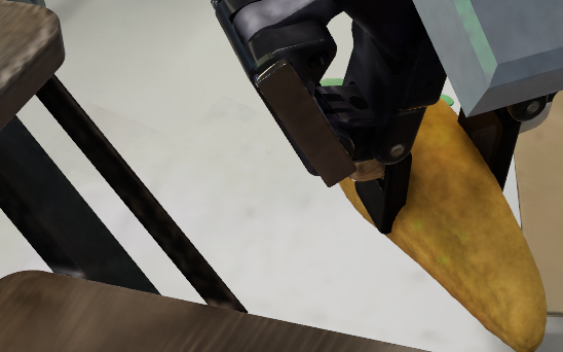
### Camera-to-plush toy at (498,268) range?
approx. 49.8 centimeters

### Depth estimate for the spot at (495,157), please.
approx. 52.4 centimeters

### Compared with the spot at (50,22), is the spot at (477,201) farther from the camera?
no

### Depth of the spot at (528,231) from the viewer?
approx. 163.8 centimeters

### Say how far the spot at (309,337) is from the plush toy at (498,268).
approx. 21.0 centimeters

